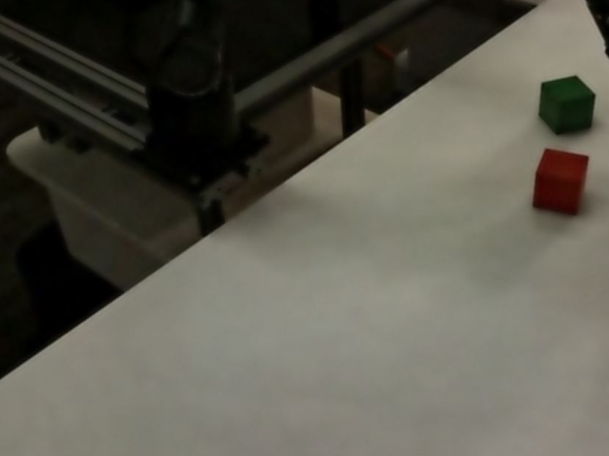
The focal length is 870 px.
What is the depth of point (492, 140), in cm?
107.9
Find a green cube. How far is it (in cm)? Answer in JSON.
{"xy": [565, 101], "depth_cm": 105.2}
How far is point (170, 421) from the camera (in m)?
0.768
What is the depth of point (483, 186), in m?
1.010
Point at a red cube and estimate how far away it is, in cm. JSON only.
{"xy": [554, 185], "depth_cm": 94.5}
